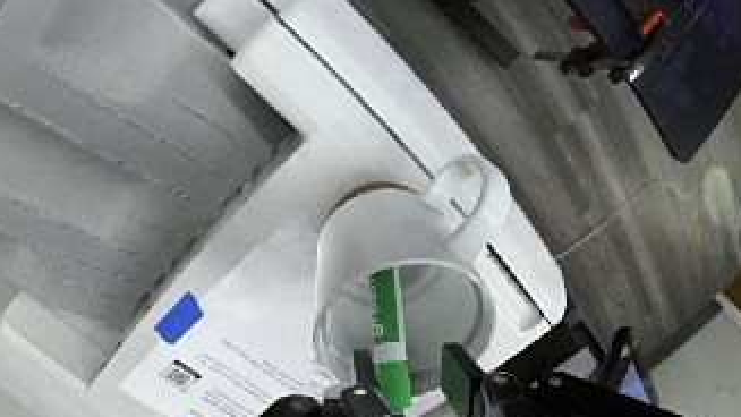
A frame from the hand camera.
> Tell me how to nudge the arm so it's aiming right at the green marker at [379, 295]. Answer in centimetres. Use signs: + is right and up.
-0.5, 2.0
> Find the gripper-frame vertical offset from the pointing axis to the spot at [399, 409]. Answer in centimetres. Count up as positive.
-3.2
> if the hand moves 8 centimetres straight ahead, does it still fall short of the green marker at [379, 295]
no
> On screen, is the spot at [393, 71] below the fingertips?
no
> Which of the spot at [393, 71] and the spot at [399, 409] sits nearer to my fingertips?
spot at [399, 409]
